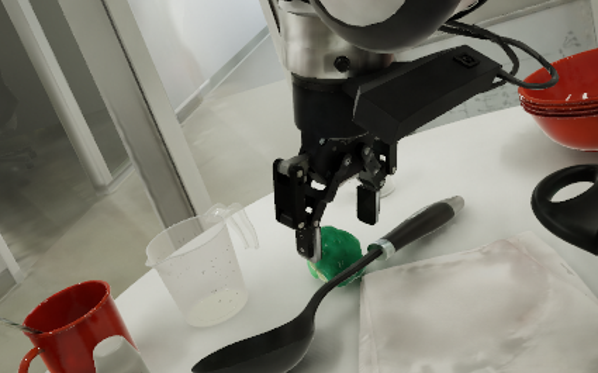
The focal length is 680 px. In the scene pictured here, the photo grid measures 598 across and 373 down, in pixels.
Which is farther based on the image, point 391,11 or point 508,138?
point 508,138

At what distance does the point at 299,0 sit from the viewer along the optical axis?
50.1 centimetres

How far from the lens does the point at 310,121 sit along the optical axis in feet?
1.790

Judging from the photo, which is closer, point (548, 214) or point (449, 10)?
point (449, 10)

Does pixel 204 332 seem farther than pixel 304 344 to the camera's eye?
Yes

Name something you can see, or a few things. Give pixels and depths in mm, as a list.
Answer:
- white napkin (508, 320): 504 mm
- black serving spoon (276, 359): 505 mm
- clear measuring cup (197, 286): 623 mm

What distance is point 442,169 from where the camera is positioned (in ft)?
2.643

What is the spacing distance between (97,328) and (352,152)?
268 millimetres

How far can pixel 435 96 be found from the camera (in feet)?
1.594

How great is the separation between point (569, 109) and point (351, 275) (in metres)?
0.275

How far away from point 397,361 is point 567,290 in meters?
0.136

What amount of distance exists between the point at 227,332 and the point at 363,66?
27.6 cm

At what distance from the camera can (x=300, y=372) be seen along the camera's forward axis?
0.535 meters

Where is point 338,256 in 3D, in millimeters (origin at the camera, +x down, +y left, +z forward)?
(64, -36, 620)

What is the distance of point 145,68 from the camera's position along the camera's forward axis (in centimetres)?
110.0

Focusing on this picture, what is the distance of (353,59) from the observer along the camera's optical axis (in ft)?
1.668

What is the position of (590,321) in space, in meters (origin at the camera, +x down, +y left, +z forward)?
(0.092, -0.197, 0.472)

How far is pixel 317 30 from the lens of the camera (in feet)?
1.639
